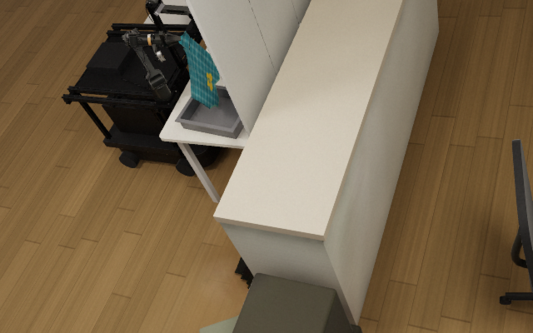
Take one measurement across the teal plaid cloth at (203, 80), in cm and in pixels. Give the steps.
Actual size ≈ 36.5 cm
Edges: (195, 41), (210, 108)
Apparent size = √((210 - 195)² + (108 - 41)²) = 69 px
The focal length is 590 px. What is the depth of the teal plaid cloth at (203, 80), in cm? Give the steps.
Depth = focal length × actual size / apparent size = 590 × 36.5 / 69 = 312.1 cm
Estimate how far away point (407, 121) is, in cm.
366.5
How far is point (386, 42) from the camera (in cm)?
294.4
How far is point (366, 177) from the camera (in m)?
2.947
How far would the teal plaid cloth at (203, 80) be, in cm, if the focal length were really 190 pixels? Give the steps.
Depth = focal length × actual size / apparent size = 190 × 36.5 / 69 = 100.5 cm
